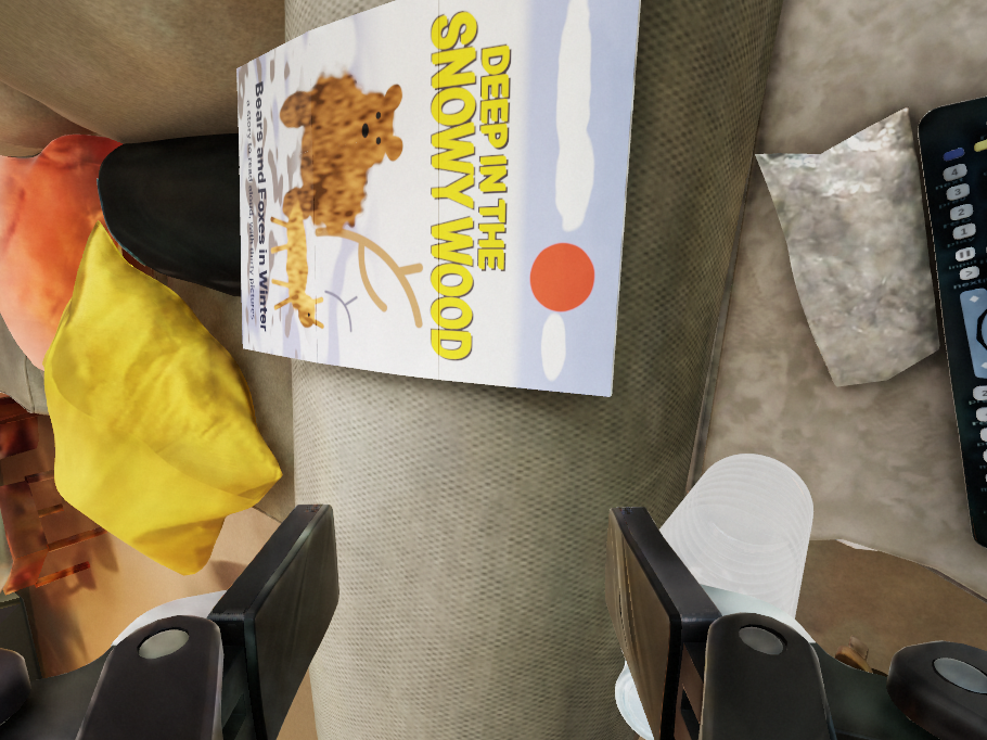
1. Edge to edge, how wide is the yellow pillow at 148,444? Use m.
My estimate is 0.34 m.
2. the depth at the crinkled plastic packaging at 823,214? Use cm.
Its depth is about 26 cm.
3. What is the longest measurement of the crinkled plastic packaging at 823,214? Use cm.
11 cm, roughly.
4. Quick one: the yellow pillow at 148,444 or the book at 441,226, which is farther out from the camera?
Probably the yellow pillow.
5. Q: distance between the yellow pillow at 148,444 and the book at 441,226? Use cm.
I'd say 68 cm.
